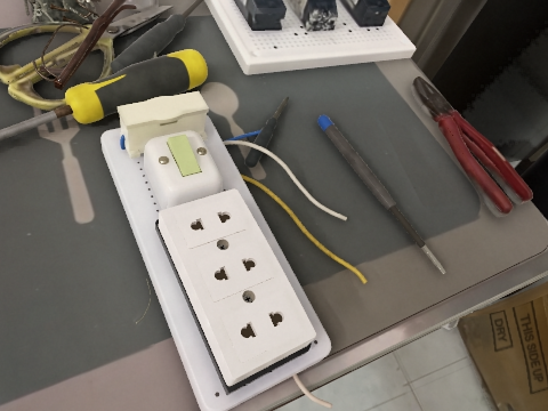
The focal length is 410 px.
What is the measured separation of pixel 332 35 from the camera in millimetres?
490

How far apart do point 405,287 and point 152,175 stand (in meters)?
0.222

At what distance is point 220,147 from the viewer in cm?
35.2

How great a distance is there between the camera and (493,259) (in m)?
0.378

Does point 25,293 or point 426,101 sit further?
point 426,101

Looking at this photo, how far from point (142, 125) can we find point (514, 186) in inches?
14.39

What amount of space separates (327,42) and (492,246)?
0.286 meters

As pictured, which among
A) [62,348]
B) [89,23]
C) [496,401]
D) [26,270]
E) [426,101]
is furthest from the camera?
[496,401]

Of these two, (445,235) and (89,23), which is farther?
(89,23)

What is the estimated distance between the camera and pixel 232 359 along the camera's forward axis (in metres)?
0.232

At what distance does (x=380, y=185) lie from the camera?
1.241 ft

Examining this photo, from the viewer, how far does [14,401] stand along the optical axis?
0.235m

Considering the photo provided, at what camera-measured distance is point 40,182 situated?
1.026 ft

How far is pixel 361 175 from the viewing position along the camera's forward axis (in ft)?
1.268

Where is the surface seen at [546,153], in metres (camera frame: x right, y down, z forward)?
(0.630, -0.120, 0.947)

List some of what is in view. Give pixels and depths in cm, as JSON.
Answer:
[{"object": "red handled pliers", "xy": [480, 145], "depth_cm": 44.2}, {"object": "yellow grey handled screwdriver", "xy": [187, 69], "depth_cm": 37.6}, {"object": "brown framed eyeglasses", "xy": [67, 50], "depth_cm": 35.7}, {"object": "yellow scissors", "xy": [17, 86], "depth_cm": 34.4}]

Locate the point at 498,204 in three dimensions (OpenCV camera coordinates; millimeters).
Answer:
(219, -1, 399)

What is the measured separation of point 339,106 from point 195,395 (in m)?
0.318
